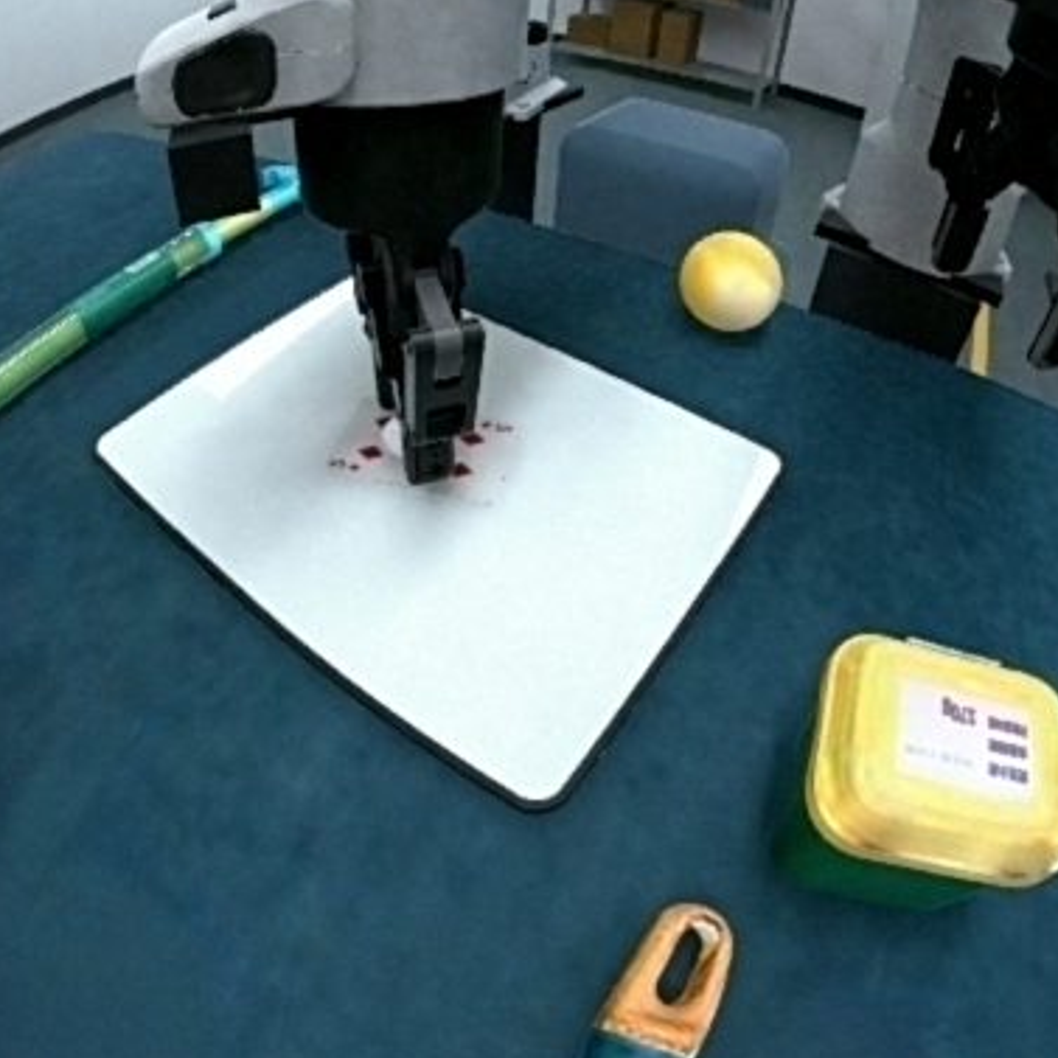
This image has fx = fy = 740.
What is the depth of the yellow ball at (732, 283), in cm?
44.1
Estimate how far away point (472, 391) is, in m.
0.259
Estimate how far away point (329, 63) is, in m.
0.179
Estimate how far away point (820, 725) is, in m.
0.199
